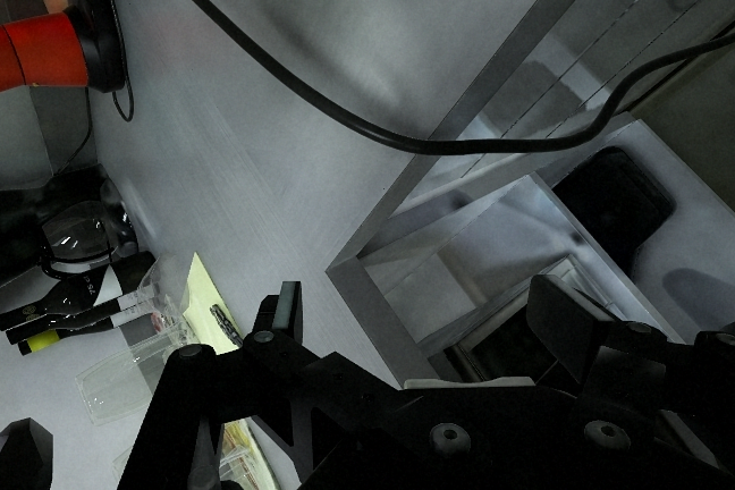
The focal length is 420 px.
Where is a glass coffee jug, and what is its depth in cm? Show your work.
Location: (85, 238)
Endpoints: (62, 211), (82, 264)
Apparent span = √((82 − 62)² + (264 − 211)²) = 57 px
Real span ≈ 12.4 cm
Distance from the camera = focal length × real span ÷ apparent span = 420 × 12.4 ÷ 57 = 91.4 cm
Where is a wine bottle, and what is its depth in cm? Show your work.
Location: (120, 284)
Endpoints: (70, 276), (83, 311)
Apparent span = √((83 − 70)² + (311 − 276)²) = 37 px
Real span ≈ 7.3 cm
Distance from the camera = focal length × real span ÷ apparent span = 420 × 7.3 ÷ 37 = 82.9 cm
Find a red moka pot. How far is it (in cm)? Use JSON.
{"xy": [3, 52], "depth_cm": 53.7}
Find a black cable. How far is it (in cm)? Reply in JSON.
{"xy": [456, 145], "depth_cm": 23.6}
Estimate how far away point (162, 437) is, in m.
0.081
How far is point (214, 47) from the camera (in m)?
0.395
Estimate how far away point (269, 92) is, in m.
0.351
